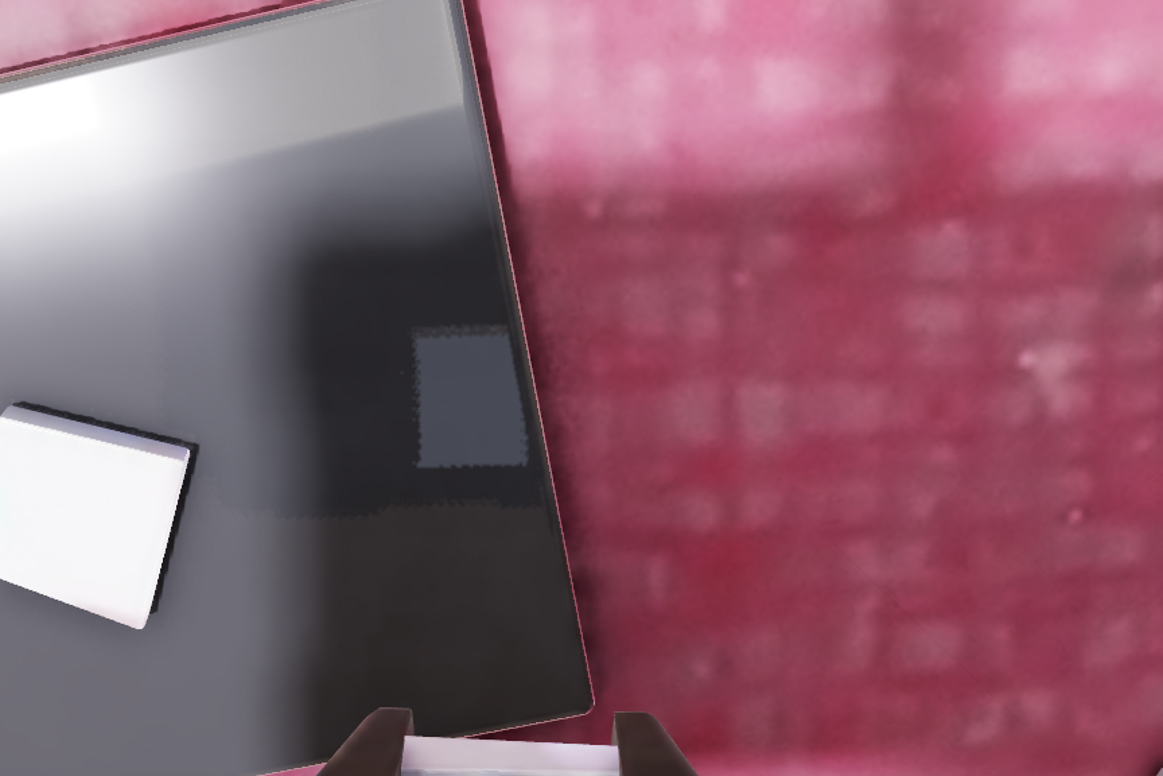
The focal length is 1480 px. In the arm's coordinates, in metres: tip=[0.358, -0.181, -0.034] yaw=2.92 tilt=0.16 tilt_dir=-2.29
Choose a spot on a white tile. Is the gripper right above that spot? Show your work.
White tile: pixel (108, 553)
Where the gripper would land: (490, 544)
Gap right in the picture ≈ -0.039 m
Gap up in the picture ≈ 0.001 m
Picture right, in the arm's axes = (cos(yaw), sin(yaw)) = (cos(2.92), sin(2.92)) = (-0.976, 0.220)
Picture up, in the arm's axes = (-sin(yaw), cos(yaw)) = (-0.220, -0.976)
Move = gap right * picture right + gap up * picture up = -0.039 * (-0.976, 0.220) + 0.001 * (-0.220, -0.976) = (0.038, -0.010) m
Goal = tip + move = (0.358, -0.181) + (0.038, -0.010) = (0.396, -0.191) m
Distance to move = sqrt(0.038^2 + (-0.010)^2) = 0.039 m
Lined up (within 0.02 m)? 0.039 >= 0.02, so no
